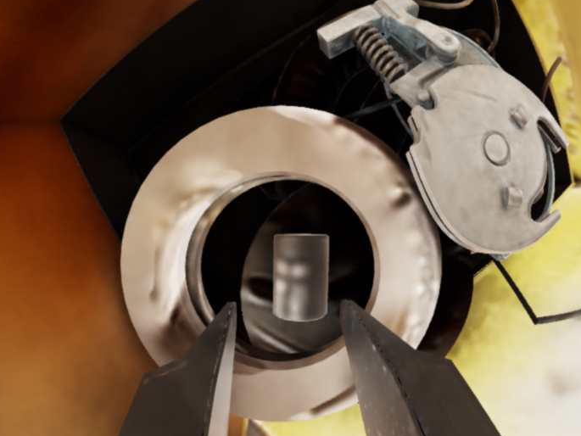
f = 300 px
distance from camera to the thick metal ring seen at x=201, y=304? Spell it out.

nine centimetres

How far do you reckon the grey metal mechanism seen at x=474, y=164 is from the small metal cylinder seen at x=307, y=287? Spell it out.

six centimetres

